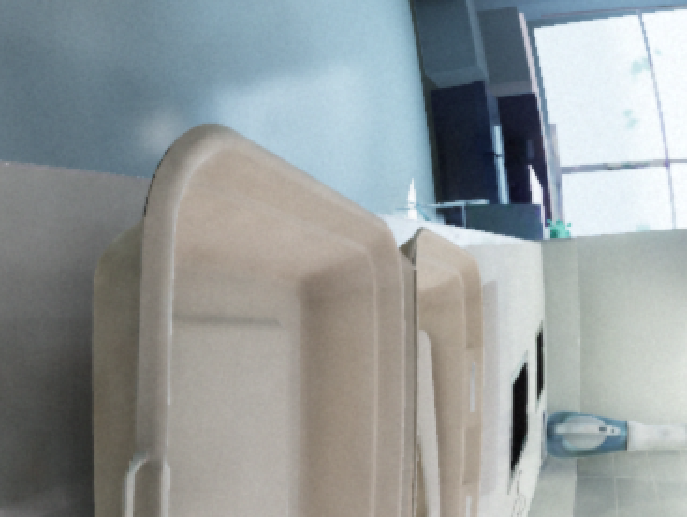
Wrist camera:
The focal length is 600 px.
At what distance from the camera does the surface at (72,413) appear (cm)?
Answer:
12.6 centimeters
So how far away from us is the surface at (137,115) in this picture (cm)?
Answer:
138.2 centimeters
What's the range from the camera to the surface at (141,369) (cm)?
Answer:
8.2 centimeters
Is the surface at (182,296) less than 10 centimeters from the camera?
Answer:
no
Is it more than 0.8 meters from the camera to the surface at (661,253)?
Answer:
yes
